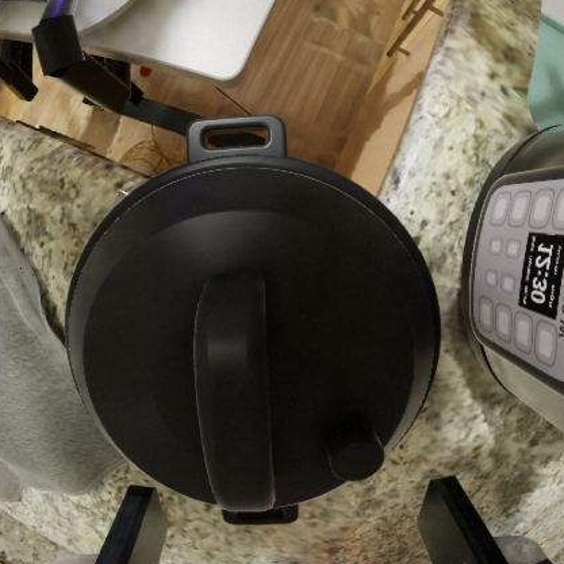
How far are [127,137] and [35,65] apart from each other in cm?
55.8

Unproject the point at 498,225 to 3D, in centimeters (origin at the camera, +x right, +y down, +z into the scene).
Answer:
(13.2, -3.1, 18.9)

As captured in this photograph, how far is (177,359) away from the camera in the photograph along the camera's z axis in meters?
0.181

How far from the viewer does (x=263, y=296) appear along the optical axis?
0.158m

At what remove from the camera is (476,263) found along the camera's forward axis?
21.0 cm

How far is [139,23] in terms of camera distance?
22.5cm

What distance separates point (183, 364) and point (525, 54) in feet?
1.274

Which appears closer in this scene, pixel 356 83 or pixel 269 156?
pixel 269 156

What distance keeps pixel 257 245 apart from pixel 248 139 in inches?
34.70

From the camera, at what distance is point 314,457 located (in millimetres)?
198

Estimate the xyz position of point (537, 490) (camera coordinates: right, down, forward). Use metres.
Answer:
(0.330, 0.279, 0.328)

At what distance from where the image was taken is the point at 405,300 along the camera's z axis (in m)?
0.195

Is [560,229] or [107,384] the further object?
[107,384]

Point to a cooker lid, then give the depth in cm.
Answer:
[223, 271], 17.8 cm

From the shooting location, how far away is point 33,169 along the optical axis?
241 mm

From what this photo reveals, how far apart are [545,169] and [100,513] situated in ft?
1.625

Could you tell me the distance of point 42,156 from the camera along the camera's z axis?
0.788 ft

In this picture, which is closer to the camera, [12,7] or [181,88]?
[12,7]
